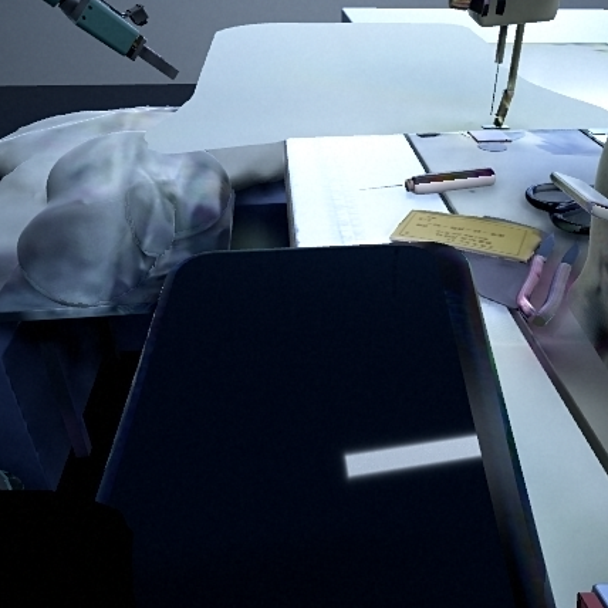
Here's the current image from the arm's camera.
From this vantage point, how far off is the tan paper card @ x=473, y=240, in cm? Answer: approx. 38.0 centimeters
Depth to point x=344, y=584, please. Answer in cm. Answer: approx. 8.7 centimeters
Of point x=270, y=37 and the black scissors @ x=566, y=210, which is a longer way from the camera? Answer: point x=270, y=37
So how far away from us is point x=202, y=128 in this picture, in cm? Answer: approx. 61.4 centimeters
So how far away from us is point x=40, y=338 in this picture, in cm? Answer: approx. 111.2 centimeters
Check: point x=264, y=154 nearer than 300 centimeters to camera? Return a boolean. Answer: true
